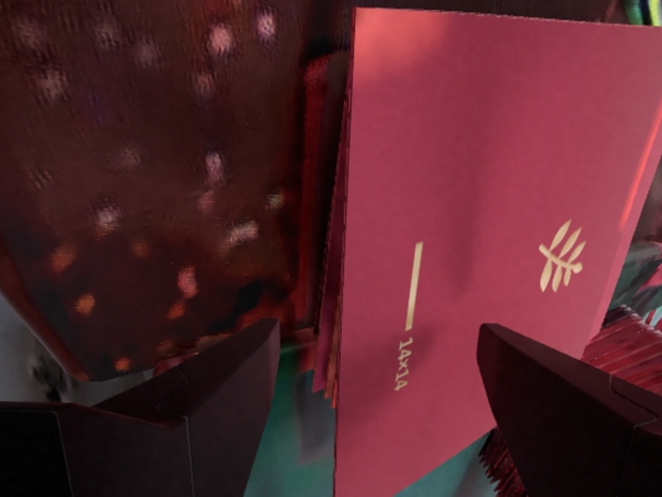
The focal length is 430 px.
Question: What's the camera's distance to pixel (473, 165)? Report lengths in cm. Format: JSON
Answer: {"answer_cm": 9.7}

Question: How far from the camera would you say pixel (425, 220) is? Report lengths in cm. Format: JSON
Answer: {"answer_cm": 9.6}

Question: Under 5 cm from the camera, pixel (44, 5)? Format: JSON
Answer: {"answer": false}

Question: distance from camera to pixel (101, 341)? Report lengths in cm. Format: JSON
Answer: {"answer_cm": 13.5}

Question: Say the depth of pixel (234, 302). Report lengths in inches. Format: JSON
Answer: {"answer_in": 6.1}

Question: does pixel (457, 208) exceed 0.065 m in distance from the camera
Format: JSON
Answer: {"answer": true}

